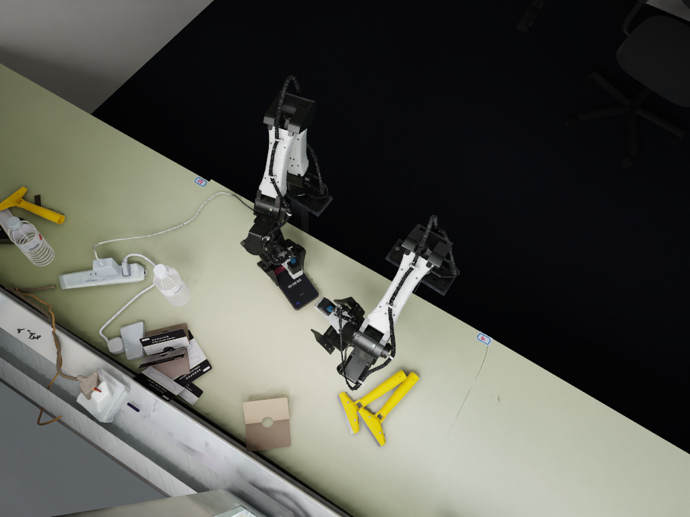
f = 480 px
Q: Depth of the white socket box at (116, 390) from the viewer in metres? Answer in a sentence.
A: From where the picture was taken, the white socket box at (116, 390) is about 1.09 metres away.
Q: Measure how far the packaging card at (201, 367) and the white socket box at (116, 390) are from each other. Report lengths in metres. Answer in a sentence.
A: The distance from the packaging card at (201, 367) to the white socket box at (116, 390) is 0.25 metres.
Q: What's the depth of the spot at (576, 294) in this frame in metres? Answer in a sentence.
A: From the lens, the spot at (576, 294) is about 2.28 metres away.
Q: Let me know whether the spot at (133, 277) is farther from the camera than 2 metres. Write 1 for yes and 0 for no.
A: 0
